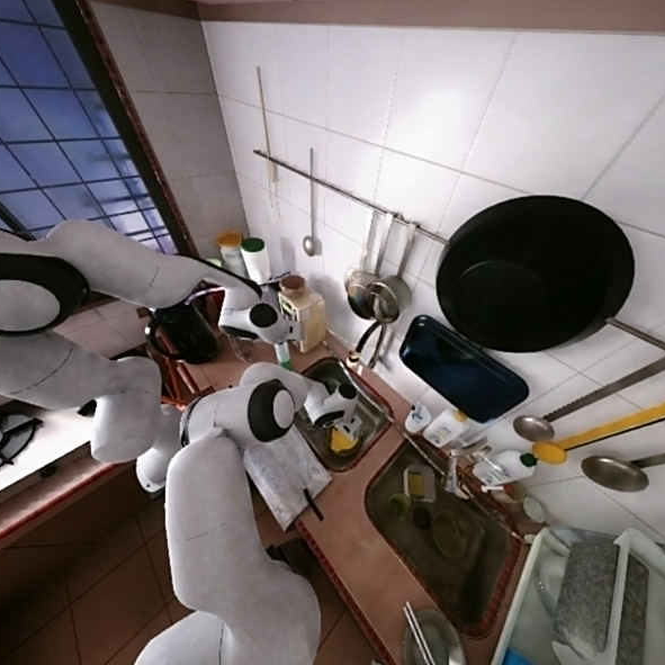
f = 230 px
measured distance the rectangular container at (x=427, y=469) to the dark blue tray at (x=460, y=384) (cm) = 45.5
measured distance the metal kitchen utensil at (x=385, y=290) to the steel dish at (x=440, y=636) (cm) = 90.1
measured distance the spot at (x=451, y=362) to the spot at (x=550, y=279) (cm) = 32.0
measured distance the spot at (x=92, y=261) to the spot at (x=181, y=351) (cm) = 66.7
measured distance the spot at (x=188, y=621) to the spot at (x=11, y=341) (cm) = 47.5
